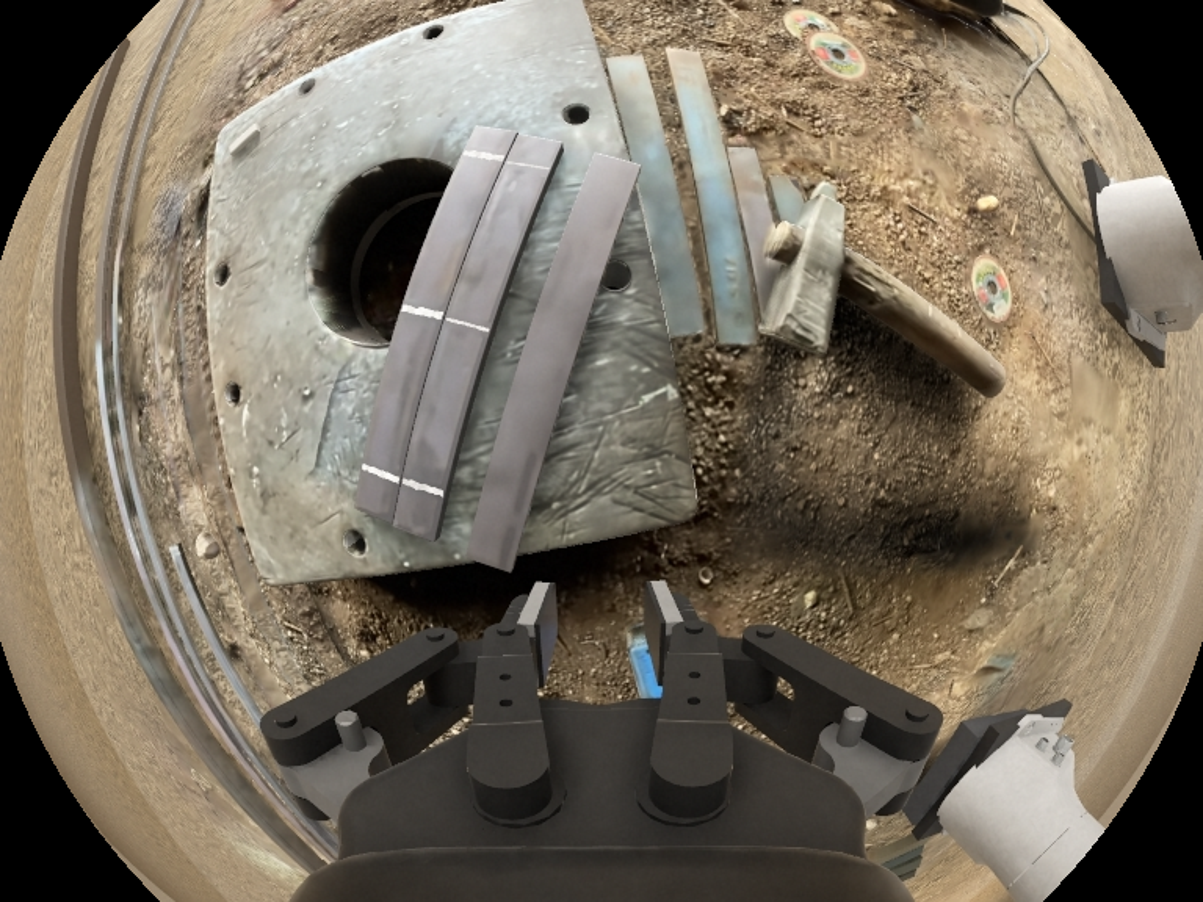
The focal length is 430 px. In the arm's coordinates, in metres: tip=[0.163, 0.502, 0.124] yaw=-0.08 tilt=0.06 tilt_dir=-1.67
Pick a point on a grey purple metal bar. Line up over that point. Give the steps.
Grey purple metal bar: pixel (597, 215)
Where the gripper would land: (600, 512)
Offset right in the picture ≈ 0.000 m
Offset up in the picture ≈ 0.162 m
Picture right, in the arm's axes = (cos(yaw), sin(yaw)) = (cos(-0.08), sin(-0.08)) = (0.997, -0.080)
Picture up, in the arm's axes = (-sin(yaw), cos(yaw)) = (0.080, 0.997)
Move = offset right * picture right + offset up * picture up = 0.000 * (0.997, -0.080) + 0.162 * (0.080, 0.997) = (0.013, 0.162) m
Target = tip + move = (0.163, 0.502) + (0.013, 0.162) = (0.176, 0.664) m
Length of the move = sqrt(0.013^2 + 0.162^2) = 0.163 m
Lined up already (within 0.02 m)? 0.163 >= 0.02, so no
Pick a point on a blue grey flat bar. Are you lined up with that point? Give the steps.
Blue grey flat bar: pixel (724, 306)
Where the gripper would land: (600, 512)
Offset right in the picture ≈ 0.081 m
Offset up in the picture ≈ 0.132 m
Picture right, in the arm's axes = (cos(yaw), sin(yaw)) = (cos(-0.08), sin(-0.08)) = (0.997, -0.080)
Picture up, in the arm's axes = (-sin(yaw), cos(yaw)) = (0.080, 0.997)
Move = offset right * picture right + offset up * picture up = 0.081 * (0.997, -0.080) + 0.132 * (0.080, 0.997) = (0.091, 0.125) m
Target = tip + move = (0.163, 0.502) + (0.091, 0.125) = (0.254, 0.627) m
Length of the move = sqrt(0.091^2 + 0.125^2) = 0.155 m
Lined up (within 0.02 m)? 0.155 >= 0.02, so no
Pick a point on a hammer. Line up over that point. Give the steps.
Hammer: pixel (799, 285)
Where the gripper would land: (600, 512)
Offset right in the picture ≈ 0.120 m
Offset up in the picture ≈ 0.142 m
Picture right, in the arm's axes = (cos(yaw), sin(yaw)) = (cos(-0.08), sin(-0.08)) = (0.997, -0.080)
Picture up, in the arm's axes = (-sin(yaw), cos(yaw)) = (0.080, 0.997)
Move = offset right * picture right + offset up * picture up = 0.120 * (0.997, -0.080) + 0.142 * (0.080, 0.997) = (0.131, 0.132) m
Target = tip + move = (0.163, 0.502) + (0.131, 0.132) = (0.294, 0.634) m
Length of the move = sqrt(0.131^2 + 0.132^2) = 0.186 m
Lined up already (within 0.02 m)? 0.186 >= 0.02, so no
